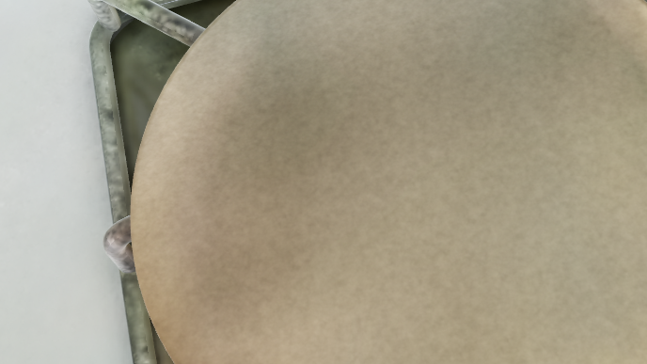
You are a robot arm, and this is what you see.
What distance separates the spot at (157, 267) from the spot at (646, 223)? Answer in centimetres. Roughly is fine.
about 14 centimetres
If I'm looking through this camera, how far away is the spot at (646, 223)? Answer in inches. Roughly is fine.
about 11 inches
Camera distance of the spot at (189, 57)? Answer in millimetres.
about 320 millimetres
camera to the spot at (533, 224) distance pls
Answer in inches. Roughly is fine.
about 11 inches
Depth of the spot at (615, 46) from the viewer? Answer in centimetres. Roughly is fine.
about 30 centimetres
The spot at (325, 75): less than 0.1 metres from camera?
no
